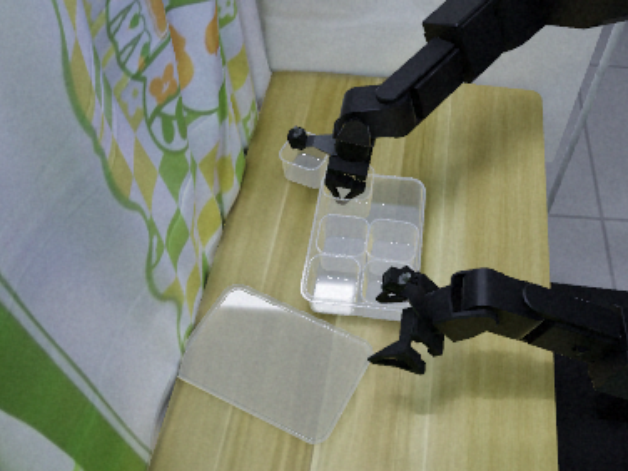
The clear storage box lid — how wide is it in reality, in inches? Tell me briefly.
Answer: About 7.5 inches.
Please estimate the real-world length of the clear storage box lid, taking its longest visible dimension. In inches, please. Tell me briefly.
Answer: About 11.2 inches, I think.
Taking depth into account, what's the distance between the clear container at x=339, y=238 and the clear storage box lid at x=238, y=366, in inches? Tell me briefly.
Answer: They're about 11.8 inches apart.
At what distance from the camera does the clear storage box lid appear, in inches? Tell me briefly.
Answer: Roughly 40.7 inches.
